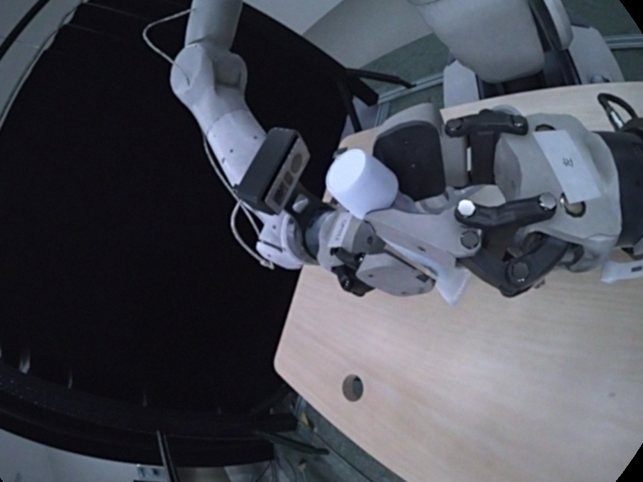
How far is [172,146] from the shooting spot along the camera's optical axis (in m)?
1.22

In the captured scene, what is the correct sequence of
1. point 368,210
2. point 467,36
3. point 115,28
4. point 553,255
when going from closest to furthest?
point 553,255 < point 368,210 < point 467,36 < point 115,28

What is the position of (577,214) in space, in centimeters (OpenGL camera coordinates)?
(9.8, 1.0, -7.0)

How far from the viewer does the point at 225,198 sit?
1.42m

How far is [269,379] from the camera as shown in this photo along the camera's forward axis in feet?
4.83

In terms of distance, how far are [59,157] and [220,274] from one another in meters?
1.13

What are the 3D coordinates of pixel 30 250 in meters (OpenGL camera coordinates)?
(-1.470, -0.051, -0.785)

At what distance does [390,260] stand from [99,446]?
1389 millimetres

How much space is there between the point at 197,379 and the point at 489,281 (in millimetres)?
1688

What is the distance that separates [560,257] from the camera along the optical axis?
75mm

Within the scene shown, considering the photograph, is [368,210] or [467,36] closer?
[368,210]

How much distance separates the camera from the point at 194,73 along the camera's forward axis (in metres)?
0.33

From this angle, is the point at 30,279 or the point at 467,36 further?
the point at 30,279

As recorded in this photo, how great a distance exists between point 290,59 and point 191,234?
4.408 ft

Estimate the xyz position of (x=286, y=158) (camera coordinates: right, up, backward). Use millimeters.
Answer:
(-27, 65, -203)

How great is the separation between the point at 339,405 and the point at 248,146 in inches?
17.28

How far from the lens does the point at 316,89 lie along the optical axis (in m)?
1.70

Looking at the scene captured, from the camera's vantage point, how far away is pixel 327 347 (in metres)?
0.48

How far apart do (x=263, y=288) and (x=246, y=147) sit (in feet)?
4.22

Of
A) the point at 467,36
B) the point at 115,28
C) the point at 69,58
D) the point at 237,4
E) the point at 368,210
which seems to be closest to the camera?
the point at 368,210

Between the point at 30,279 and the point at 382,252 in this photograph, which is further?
the point at 30,279

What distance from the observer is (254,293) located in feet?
5.02

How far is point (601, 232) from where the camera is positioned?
63mm
